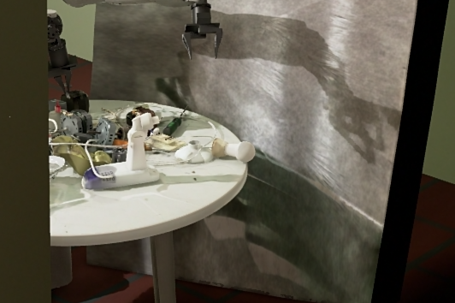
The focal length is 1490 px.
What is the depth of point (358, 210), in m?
4.782
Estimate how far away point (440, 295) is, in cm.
501.5
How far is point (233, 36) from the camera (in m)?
4.748
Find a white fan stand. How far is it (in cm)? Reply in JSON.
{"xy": [137, 133], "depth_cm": 416.3}
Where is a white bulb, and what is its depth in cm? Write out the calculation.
Pixel: (218, 148)
Opposite edges: (211, 147), (254, 152)
Apparent size = √((254 − 211)² + (152 − 147)²) = 43 px
Real size ≈ 13.0 cm
Depth = focal length × real size ÷ apparent size = 1490 × 13.0 ÷ 43 = 450.5 cm
